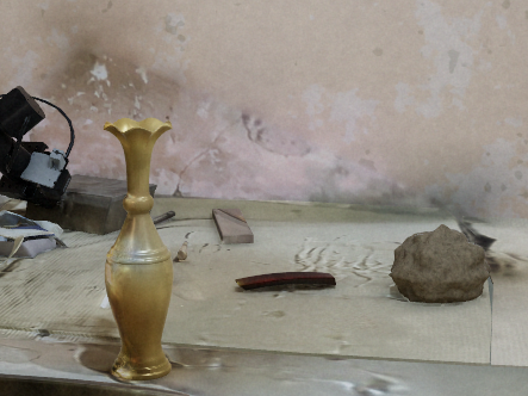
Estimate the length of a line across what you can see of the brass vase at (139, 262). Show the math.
Physical size ≈ 30.1 cm
Endpoints: (138, 121), (140, 380)
Size in pixels = √((140 - 138)² + (380 - 121)²) = 259 px
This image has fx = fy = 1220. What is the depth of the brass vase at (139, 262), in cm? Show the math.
Distance = focal length · physical size / size in pixels = 1220 · 30.1 / 259 = 141.8 cm
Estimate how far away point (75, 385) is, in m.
1.296
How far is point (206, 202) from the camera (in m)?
2.246
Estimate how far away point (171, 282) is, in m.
1.411
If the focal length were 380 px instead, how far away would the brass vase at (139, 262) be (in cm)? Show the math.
Distance = focal length · physical size / size in pixels = 380 · 30.1 / 259 = 44.2 cm
